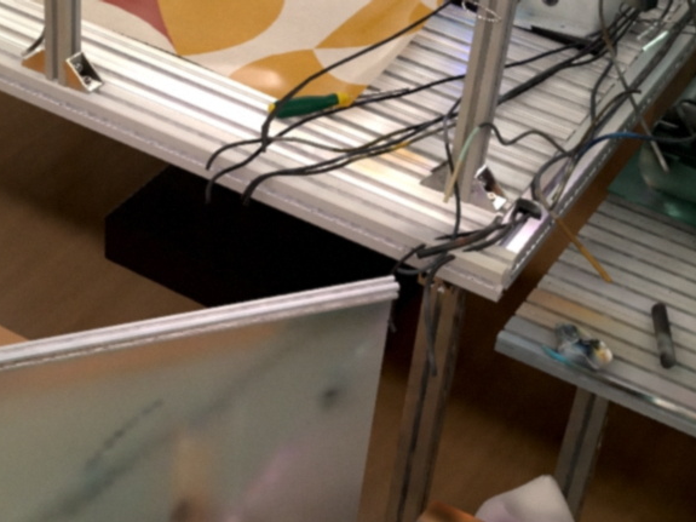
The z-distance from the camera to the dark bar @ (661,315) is 5.1 feet.
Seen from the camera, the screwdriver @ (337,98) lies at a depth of 5.6 feet.
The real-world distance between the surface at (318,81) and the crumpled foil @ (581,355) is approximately 1.6 feet.
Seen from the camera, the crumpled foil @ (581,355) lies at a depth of 4.9 feet.
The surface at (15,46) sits 5.8 feet from the camera.
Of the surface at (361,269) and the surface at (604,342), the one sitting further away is the surface at (361,269).
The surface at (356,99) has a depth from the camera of 5.8 feet.
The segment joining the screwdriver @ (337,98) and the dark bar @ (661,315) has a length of 1.4 feet.
